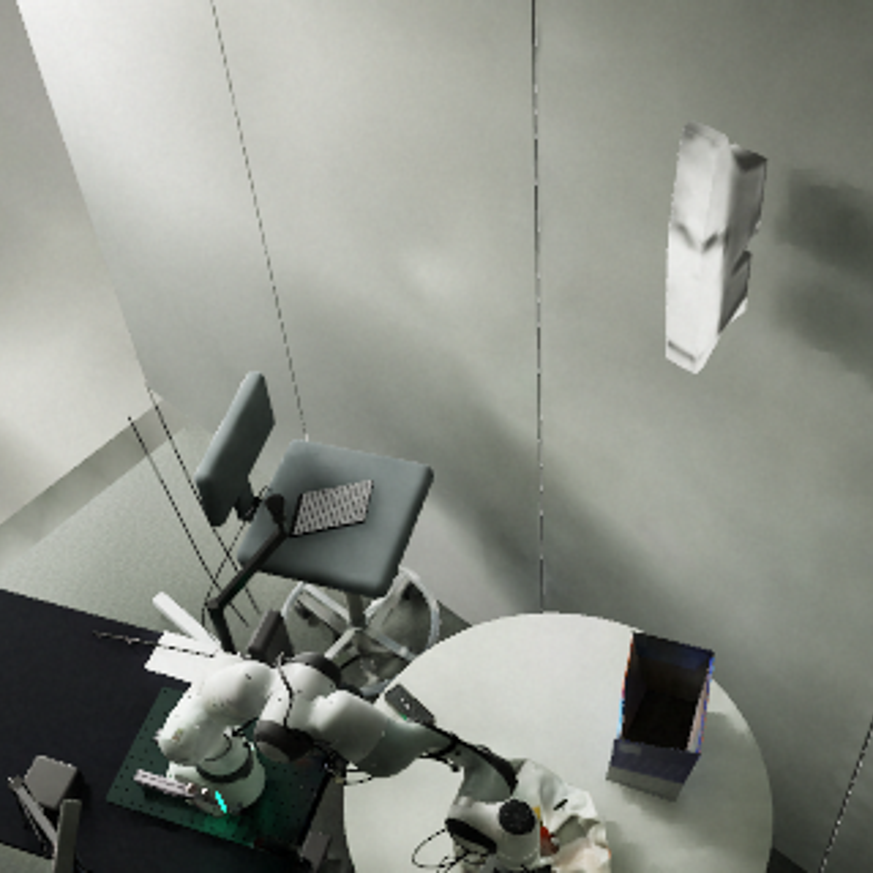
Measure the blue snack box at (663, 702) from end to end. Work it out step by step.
True size ≈ 32.5 cm
Edge pixels: (648, 793), (674, 641)
Apparent size = √((674 − 648)² + (793 − 641)²) = 154 px
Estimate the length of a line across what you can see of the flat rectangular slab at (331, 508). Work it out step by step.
True size ≈ 21.8 cm
Edge pixels: (292, 516), (370, 501)
Apparent size = √((370 − 292)² + (516 − 501)²) = 79 px
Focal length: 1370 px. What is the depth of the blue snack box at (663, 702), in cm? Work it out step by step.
Depth = focal length × true size ÷ apparent size = 1370 × 32.5 ÷ 154 = 289.1 cm
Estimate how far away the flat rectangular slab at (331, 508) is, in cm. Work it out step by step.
Depth = focal length × true size ÷ apparent size = 1370 × 21.8 ÷ 79 = 378.1 cm
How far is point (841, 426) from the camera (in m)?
2.618
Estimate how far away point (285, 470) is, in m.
3.881
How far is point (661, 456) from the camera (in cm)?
311.3
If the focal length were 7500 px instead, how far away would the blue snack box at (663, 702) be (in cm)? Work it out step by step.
Depth = focal length × true size ÷ apparent size = 7500 × 32.5 ÷ 154 = 1582.8 cm
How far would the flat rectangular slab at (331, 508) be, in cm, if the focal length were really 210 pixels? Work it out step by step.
Depth = focal length × true size ÷ apparent size = 210 × 21.8 ÷ 79 = 57.9 cm
